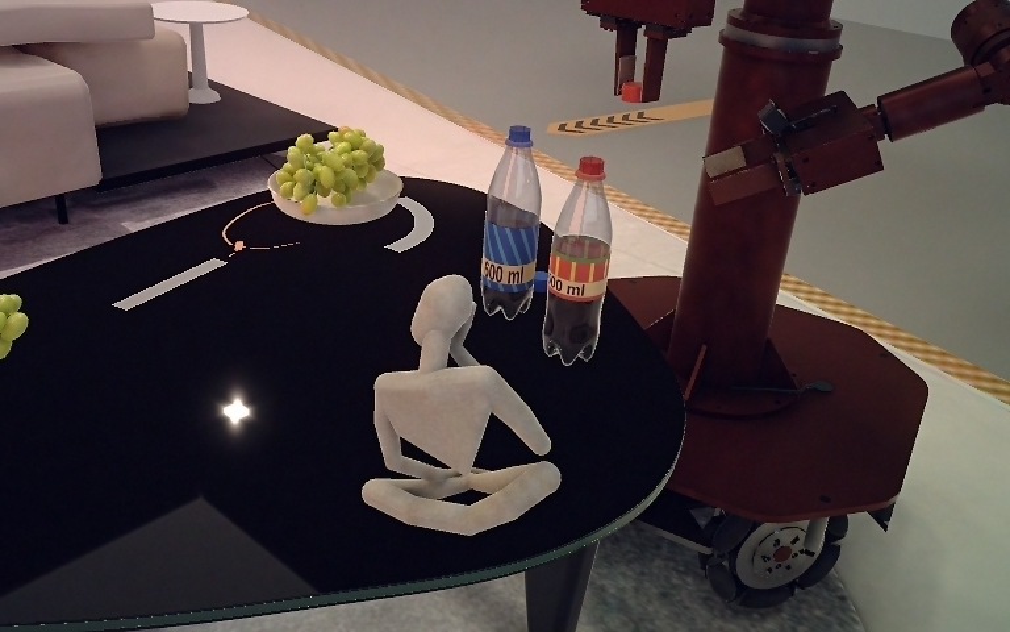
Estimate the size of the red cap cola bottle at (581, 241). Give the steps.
Real span: about 23.1 cm
Opposite edges: (568, 365), (591, 155)
Apparent span = sqrt((591 - 568)^2 + (365 - 155)^2) = 211 px
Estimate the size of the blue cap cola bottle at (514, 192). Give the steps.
Real span: about 22.2 cm
Opposite edges: (504, 314), (520, 125)
Apparent span = sqrt((520 - 504)^2 + (314 - 125)^2) = 190 px
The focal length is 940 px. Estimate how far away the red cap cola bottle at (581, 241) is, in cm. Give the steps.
Distance = focal length * real span / apparent span = 940 * 23.1 / 211 = 102.9 cm
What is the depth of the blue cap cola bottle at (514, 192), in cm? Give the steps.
Distance = focal length * real span / apparent span = 940 * 22.2 / 190 = 109.8 cm
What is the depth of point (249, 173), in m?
2.582
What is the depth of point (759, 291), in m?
1.222
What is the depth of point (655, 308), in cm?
151.2
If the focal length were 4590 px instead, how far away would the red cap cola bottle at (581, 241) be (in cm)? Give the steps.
Distance = focal length * real span / apparent span = 4590 * 23.1 / 211 = 502.5 cm
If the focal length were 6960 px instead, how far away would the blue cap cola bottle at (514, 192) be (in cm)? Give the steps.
Distance = focal length * real span / apparent span = 6960 * 22.2 / 190 = 813.2 cm
